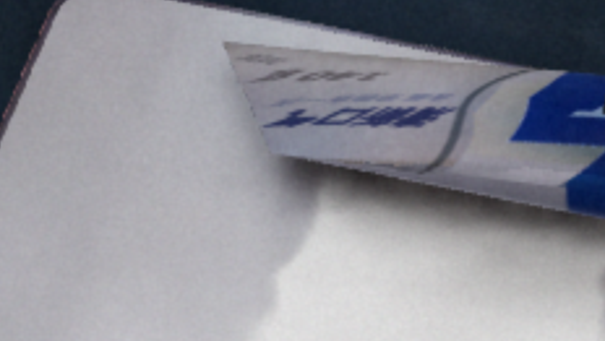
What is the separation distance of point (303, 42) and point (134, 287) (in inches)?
3.37

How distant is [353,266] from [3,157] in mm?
89

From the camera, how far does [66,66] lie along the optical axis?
2.943ft

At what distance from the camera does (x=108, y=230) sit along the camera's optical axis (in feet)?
2.83

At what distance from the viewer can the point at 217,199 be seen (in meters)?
0.87

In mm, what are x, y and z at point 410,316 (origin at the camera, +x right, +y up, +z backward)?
(25, -33, -846)

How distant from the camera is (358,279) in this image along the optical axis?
853 millimetres

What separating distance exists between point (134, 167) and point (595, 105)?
0.11 metres

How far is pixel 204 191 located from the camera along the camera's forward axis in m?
0.87

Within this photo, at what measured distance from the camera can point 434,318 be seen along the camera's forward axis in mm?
845

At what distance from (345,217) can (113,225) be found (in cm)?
5.4

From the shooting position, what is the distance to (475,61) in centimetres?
89.8

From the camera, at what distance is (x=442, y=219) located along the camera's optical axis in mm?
865

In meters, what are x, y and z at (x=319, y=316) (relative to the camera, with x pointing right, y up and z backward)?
(0.004, -0.033, -0.846)

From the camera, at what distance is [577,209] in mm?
844

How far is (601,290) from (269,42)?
0.11 m

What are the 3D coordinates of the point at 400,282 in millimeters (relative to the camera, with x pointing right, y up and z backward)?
(22, -26, -852)
